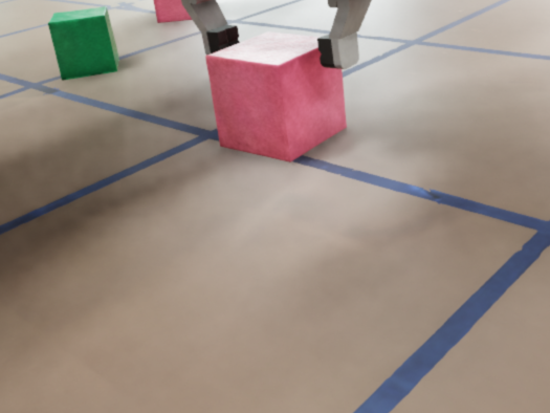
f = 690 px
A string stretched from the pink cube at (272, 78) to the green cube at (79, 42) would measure 30 centimetres.
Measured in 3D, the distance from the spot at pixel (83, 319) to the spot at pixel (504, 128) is 26 centimetres.
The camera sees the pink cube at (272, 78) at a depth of 39 centimetres.
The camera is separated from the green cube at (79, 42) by 62 centimetres.
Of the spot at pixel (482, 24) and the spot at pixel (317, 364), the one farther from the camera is the spot at pixel (482, 24).
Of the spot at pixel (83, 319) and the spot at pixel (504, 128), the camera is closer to the spot at pixel (83, 319).
